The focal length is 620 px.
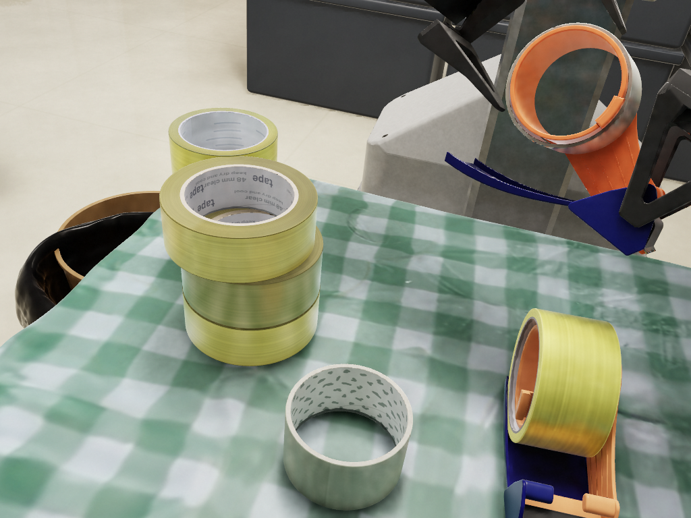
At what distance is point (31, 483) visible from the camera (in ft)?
1.27

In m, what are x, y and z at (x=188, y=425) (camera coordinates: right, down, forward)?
(-0.110, 0.117, 0.436)

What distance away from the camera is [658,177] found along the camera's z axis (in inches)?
16.72

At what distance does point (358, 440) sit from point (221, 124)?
0.31 metres

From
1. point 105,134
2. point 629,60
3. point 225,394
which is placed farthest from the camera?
point 105,134

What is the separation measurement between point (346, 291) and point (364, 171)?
533 mm

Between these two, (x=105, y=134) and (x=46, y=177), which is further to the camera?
(x=105, y=134)

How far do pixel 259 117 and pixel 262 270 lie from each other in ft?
0.61

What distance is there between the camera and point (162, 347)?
493 mm

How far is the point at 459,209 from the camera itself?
1040 mm

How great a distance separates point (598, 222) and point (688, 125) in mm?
76

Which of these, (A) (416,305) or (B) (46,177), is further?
(B) (46,177)

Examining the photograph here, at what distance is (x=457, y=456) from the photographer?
435mm

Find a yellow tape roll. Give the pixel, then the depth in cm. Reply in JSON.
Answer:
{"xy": [563, 409], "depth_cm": 38.9}

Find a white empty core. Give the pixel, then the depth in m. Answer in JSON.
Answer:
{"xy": [397, 421], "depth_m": 0.425}

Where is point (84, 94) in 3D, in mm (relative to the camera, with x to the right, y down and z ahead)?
(-790, -498, 1878)

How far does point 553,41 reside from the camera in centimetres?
42.1

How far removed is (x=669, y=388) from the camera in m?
0.51

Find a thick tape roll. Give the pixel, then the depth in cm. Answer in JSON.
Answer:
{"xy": [281, 255], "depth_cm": 43.3}

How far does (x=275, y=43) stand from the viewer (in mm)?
1869
